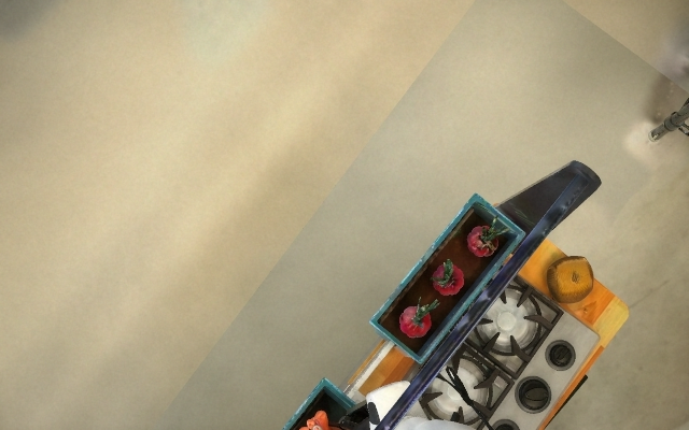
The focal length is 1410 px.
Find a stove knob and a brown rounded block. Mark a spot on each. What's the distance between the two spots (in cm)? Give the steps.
Stove knob: pixel (536, 393), depth ≈ 223.9 cm
Brown rounded block: pixel (562, 273), depth ≈ 226.7 cm
Offset in the image plane ≈ 19.6 cm
Depth offset = 226.7 - 223.9 = 2.8 cm
Straight-line distance = √(offset in the image plane² + depth offset²) = √(19.6² + 2.8²) = 19.8 cm
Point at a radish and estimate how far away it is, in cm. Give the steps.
Pixel: (483, 246)
Edge pixels: (478, 227), (497, 246)
Apparent size = √((497 - 478)² + (246 - 227)²) = 27 px
Actual size ≈ 4.1 cm
Distance = focal length × actual size / apparent size = 1410 × 4.1 / 27 = 214.1 cm
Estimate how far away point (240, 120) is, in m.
2.897
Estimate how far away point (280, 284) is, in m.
2.843
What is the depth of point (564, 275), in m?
2.266
